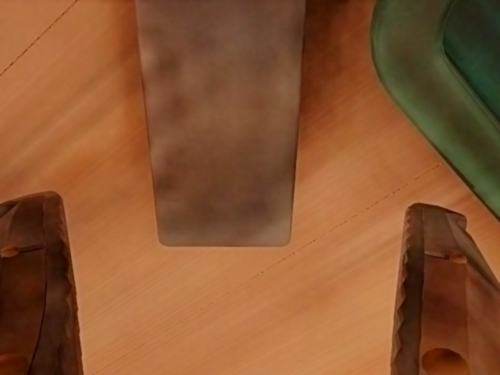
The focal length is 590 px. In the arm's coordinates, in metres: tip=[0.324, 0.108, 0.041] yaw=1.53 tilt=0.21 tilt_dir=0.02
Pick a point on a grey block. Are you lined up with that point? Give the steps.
Grey block: pixel (216, 73)
Spot straight below the gripper: (237, 130)
Offset right in the picture ≈ -0.007 m
Offset up in the picture ≈ 0.022 m
Picture right, in the arm's axes = (cos(yaw), sin(yaw)) = (cos(1.53), sin(1.53)) = (0.041, 0.999)
Picture up, in the arm's axes = (-sin(yaw), cos(yaw)) = (-0.999, 0.041)
Move = offset right * picture right + offset up * picture up = -0.007 * (0.041, 0.999) + 0.022 * (-0.999, 0.041) = (-0.022, -0.006) m
Goal = tip + move = (0.324, 0.108) + (-0.022, -0.006) = (0.302, 0.102) m
Distance to move = sqrt((-0.022)^2 + (-0.006)^2) = 0.023 m
Lined up (within 0.02 m)? 0.023 >= 0.02, so no
